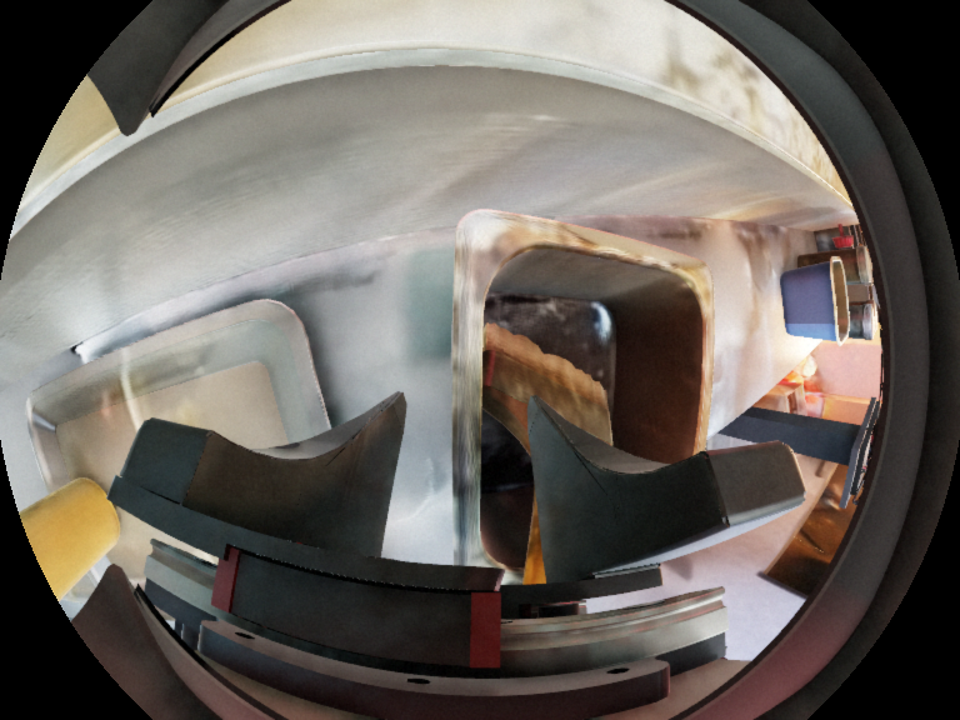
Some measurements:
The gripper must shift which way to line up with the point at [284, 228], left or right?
Left

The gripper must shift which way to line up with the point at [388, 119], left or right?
Left

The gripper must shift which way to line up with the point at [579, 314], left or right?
Right

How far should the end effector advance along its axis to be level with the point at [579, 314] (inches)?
Approximately 3.5 inches

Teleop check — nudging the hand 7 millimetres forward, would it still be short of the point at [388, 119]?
Yes

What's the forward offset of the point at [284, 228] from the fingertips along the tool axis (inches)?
Approximately 1.7 inches

